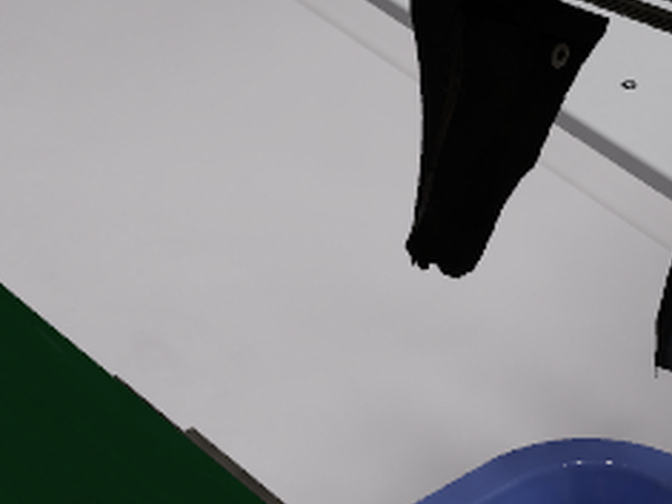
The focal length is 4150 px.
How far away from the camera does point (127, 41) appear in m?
1.324

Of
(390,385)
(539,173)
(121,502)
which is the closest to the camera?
(121,502)

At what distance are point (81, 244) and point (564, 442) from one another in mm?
208

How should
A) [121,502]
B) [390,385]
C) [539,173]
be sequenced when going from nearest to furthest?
[121,502], [390,385], [539,173]

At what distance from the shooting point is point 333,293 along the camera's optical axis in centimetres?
119.5

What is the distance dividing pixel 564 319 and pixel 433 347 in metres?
0.040

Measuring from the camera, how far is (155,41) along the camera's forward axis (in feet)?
4.343

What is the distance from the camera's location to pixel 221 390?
115.3 centimetres

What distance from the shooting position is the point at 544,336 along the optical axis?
3.848ft

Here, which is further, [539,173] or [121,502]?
[539,173]

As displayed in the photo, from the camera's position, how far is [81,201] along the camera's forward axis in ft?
4.072

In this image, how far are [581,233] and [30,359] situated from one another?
232mm

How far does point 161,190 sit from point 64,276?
5.4cm

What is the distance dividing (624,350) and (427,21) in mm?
228

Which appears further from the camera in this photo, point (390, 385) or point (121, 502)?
point (390, 385)

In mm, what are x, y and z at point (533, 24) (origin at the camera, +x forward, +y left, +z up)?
(971, -46, 53)

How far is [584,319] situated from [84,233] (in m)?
0.154

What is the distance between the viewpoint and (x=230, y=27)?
133.0cm

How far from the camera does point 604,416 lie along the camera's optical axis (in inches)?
44.81

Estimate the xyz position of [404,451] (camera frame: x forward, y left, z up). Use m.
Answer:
(1.126, -0.019, -0.054)

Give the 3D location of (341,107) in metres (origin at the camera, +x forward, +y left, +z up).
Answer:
(1.285, -0.002, 0.045)

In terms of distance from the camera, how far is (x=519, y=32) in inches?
38.07
